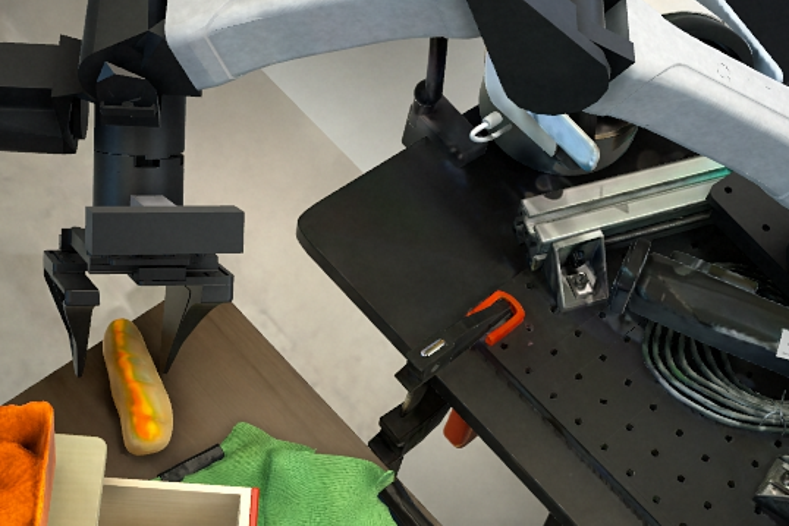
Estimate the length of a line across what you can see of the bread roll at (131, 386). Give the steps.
Physical span ~ 3.4 cm
Edges: (111, 392), (161, 379)
Span in the image = sqrt((161 - 111)**2 + (392 - 379)**2) = 52 px
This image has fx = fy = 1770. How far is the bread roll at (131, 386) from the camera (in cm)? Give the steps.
Distance = focal length * physical span / span in the image = 1770 * 3.4 / 52 = 115.7 cm
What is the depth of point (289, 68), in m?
2.308
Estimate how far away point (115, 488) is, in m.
1.062
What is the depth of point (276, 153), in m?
2.226
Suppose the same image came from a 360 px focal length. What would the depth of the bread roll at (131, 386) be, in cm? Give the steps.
Distance = focal length * physical span / span in the image = 360 * 3.4 / 52 = 23.5 cm
